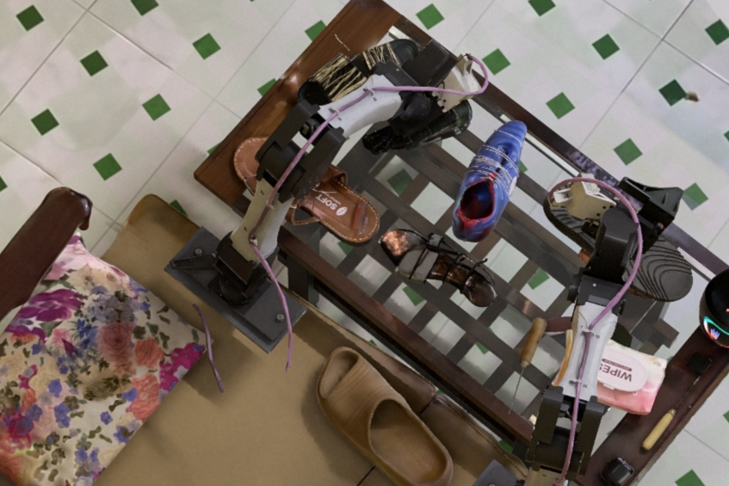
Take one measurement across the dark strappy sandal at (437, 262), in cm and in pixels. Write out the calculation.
Real size: about 20.7 cm
Endpoints: (380, 240), (494, 284)
Size in pixels = sqrt((494 - 380)^2 + (284 - 240)^2) = 122 px
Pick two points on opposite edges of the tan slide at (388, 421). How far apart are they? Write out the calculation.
Real size: about 11.6 cm
Endpoints: (359, 451), (407, 403)
Size in pixels = sqrt((407 - 359)^2 + (451 - 403)^2) = 68 px
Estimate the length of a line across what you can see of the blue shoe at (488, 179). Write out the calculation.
Real size: about 8.4 cm
Endpoints: (465, 172), (513, 188)
Size in pixels = sqrt((513 - 465)^2 + (188 - 172)^2) = 51 px
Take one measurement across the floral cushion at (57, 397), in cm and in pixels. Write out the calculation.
Real size: about 38.4 cm
Endpoints: (0, 470), (144, 287)
Size in pixels = sqrt((144 - 0)^2 + (470 - 287)^2) = 233 px
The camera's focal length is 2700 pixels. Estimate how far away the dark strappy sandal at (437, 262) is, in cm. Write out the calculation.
Distance from the camera = focal length * real size / size in pixels = 2700 * 20.7 / 122 = 458.1 cm
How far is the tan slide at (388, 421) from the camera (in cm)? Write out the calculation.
Distance from the camera = focal length * real size / size in pixels = 2700 * 11.6 / 68 = 460.6 cm
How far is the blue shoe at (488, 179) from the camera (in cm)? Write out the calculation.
Distance from the camera = focal length * real size / size in pixels = 2700 * 8.4 / 51 = 444.7 cm
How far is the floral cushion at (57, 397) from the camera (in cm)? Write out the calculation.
Distance from the camera = focal length * real size / size in pixels = 2700 * 38.4 / 233 = 445.0 cm
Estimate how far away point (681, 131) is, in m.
5.023
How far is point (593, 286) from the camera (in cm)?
406.3
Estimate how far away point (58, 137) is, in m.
5.002
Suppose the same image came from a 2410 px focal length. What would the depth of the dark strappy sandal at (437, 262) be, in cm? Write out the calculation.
Distance from the camera = focal length * real size / size in pixels = 2410 * 20.7 / 122 = 408.9 cm
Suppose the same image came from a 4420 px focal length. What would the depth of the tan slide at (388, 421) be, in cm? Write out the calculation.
Distance from the camera = focal length * real size / size in pixels = 4420 * 11.6 / 68 = 754.0 cm
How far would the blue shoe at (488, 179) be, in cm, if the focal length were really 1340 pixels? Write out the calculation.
Distance from the camera = focal length * real size / size in pixels = 1340 * 8.4 / 51 = 220.7 cm
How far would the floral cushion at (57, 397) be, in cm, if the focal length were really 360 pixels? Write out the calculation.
Distance from the camera = focal length * real size / size in pixels = 360 * 38.4 / 233 = 59.3 cm
